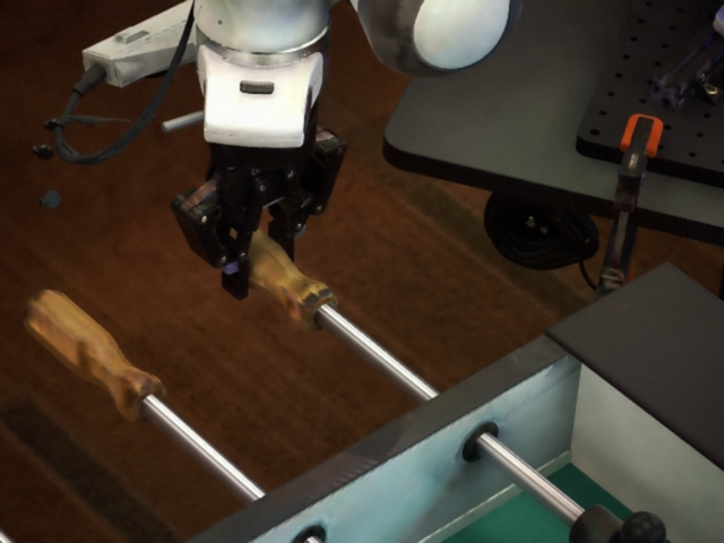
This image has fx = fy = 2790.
Range to the foosball rod handle at (61, 333) in m? Number only.
=> 1.87
Which would the camera see as farther away: the point at (46, 223) or the point at (289, 66)?
=> point at (46, 223)
Of the point at (722, 524) and the point at (132, 324), which sits deeper in the scene?
=> point at (132, 324)
